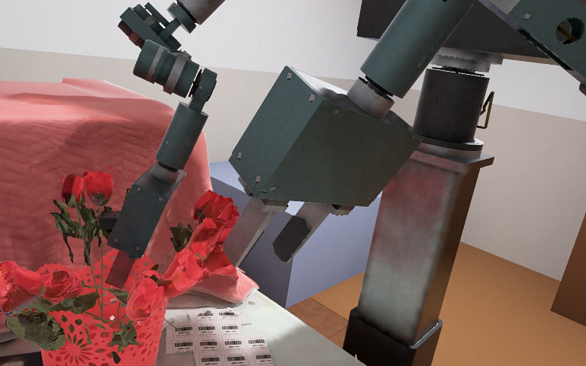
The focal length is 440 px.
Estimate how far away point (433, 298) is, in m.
0.785
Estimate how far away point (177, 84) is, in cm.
53.0
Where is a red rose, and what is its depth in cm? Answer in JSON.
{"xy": [188, 274], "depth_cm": 42.6}
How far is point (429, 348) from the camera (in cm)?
83.4
